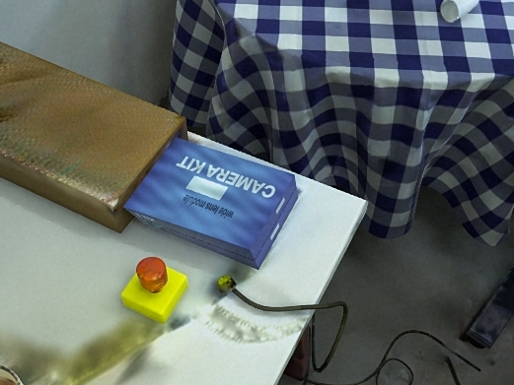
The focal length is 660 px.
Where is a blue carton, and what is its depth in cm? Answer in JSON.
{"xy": [200, 190], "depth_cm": 96.2}
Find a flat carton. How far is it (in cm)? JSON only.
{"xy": [71, 150], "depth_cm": 98.3}
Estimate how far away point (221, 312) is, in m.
0.929
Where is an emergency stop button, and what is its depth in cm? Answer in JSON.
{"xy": [151, 291], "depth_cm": 90.6}
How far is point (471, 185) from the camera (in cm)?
149.2
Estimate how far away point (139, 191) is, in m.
0.959
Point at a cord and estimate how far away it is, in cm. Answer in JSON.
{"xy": [257, 305], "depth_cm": 92.0}
